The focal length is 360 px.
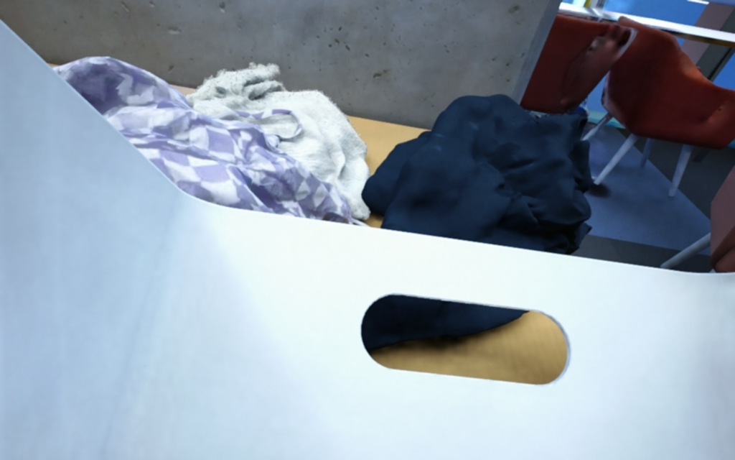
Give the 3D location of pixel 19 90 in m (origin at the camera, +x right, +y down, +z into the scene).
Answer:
(-0.080, -0.032, 0.082)

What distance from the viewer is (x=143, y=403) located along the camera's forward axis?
0.464ft

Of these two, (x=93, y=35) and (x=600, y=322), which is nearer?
(x=600, y=322)

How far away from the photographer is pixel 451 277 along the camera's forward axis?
0.18 metres

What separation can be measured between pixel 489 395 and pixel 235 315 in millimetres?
119

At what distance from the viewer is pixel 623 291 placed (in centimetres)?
18.4

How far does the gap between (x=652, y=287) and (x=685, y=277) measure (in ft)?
0.07

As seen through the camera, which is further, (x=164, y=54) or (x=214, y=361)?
(x=164, y=54)

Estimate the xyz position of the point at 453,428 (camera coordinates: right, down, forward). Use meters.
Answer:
(0.037, 0.085, 0.155)

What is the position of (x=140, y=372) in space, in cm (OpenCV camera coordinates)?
(-8.9, 5.6, 14.1)

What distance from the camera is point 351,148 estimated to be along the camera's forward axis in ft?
1.28

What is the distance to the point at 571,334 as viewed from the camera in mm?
174

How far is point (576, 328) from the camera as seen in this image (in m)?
0.17

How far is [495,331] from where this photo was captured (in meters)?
0.26

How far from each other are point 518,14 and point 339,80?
0.763 ft

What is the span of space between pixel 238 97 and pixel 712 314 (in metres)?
0.38

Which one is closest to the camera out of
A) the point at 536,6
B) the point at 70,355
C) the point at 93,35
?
the point at 70,355

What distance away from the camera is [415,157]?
0.27m

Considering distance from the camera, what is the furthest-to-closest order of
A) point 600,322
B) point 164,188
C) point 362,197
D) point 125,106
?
1. point 362,197
2. point 125,106
3. point 600,322
4. point 164,188

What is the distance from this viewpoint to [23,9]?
47.4 centimetres

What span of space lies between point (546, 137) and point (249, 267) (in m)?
0.26

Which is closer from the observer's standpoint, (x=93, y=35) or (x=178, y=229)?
(x=178, y=229)

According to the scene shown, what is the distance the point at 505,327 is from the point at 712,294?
4.61 inches
